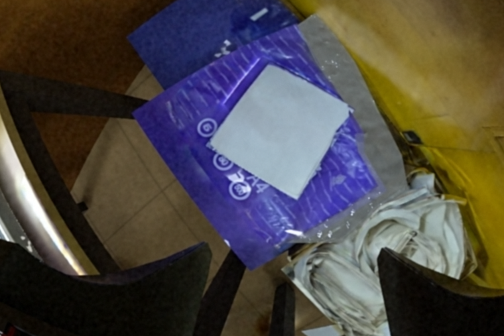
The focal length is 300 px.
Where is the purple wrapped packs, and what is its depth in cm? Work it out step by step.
Position in the image: (339, 194)
Edges: (195, 204), (368, 89)
Size in pixels = √((368 - 195)² + (204 - 89)²) = 208 px
Actual size ≈ 40.9 cm
Distance from the camera = focal length · actual size / size in pixels = 300 · 40.9 / 208 = 59.0 cm
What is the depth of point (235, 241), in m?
0.578
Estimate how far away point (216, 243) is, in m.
1.012
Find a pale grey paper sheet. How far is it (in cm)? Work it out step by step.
Position in the image: (274, 130)
Edges: (253, 174), (308, 82)
Size in pixels = √((308 - 253)² + (174 - 82)²) = 107 px
Actual size ≈ 20.4 cm
Distance from the camera = focal length · actual size / size in pixels = 300 · 20.4 / 107 = 57.2 cm
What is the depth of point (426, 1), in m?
0.242
